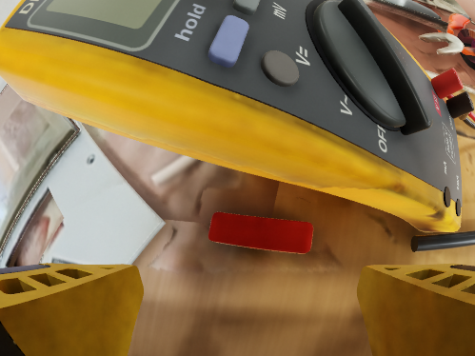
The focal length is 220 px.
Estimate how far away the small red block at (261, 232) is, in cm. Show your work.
Real size ≈ 5.3 cm
Edge pixels: (209, 227), (312, 238)
Size in the image = √((312 − 209)² + (238 − 227)²) = 104 px
Distance = focal length × real size ÷ size in the image = 220 × 5.3 ÷ 104 = 11.2 cm
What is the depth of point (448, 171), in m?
0.069
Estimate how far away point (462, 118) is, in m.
0.085
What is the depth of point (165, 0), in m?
0.033
